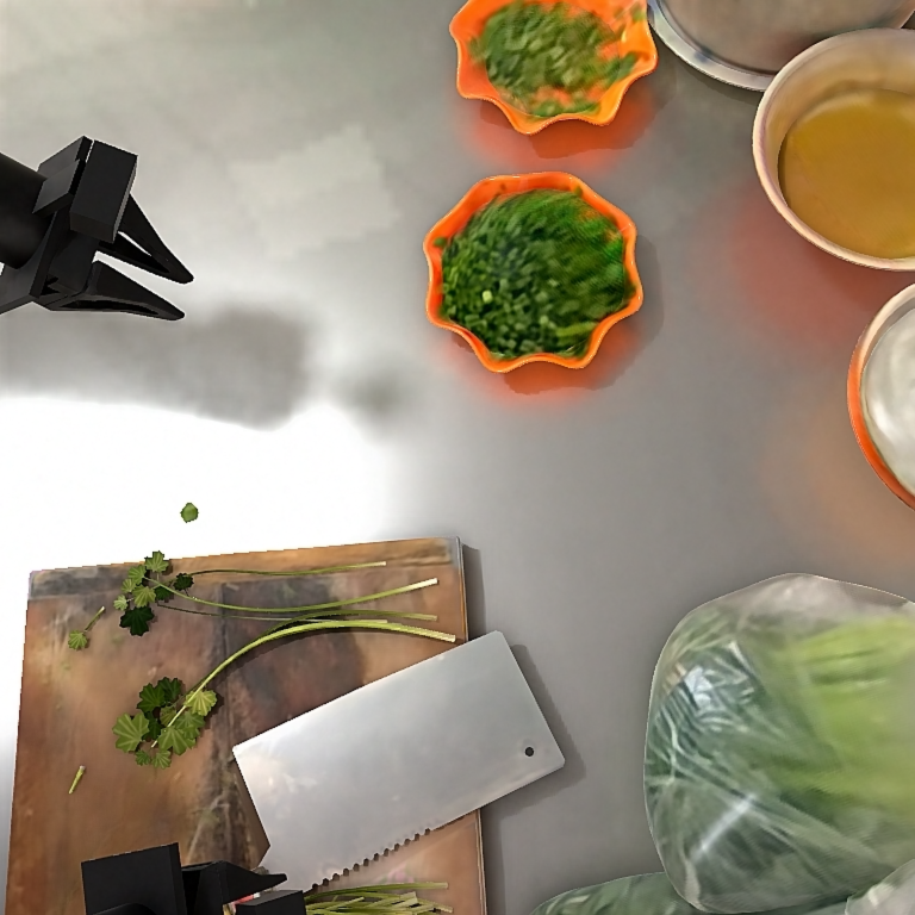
Query: Looking at the picture, what's the actual width of the orange bowl at (480,192)?
Result: 5.9 in
Query: distance from camera to the wooden cutting board at (55,828)?
Result: 24.2 in
Query: i need the depth for the small orange bowl at (632,23)
Result: 29.5 in
Query: what is distance between the orange bowl at (480,192) and the small orange bowl at (632,23)
Result: 7.5 in
